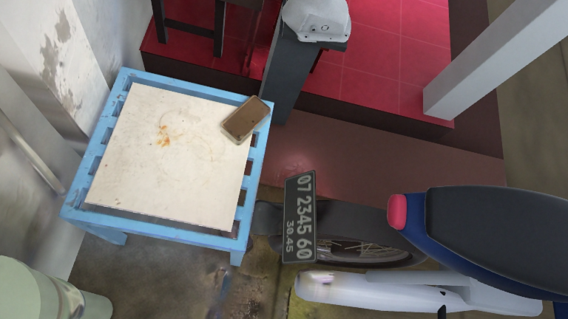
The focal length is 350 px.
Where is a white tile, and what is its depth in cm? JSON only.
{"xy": [174, 144], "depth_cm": 101.4}
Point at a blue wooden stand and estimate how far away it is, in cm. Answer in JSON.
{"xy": [125, 79], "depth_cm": 107.2}
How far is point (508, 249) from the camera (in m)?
0.76
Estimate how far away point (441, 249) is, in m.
0.79
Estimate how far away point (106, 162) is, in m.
0.96
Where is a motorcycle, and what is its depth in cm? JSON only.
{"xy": [506, 226], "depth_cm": 77.2}
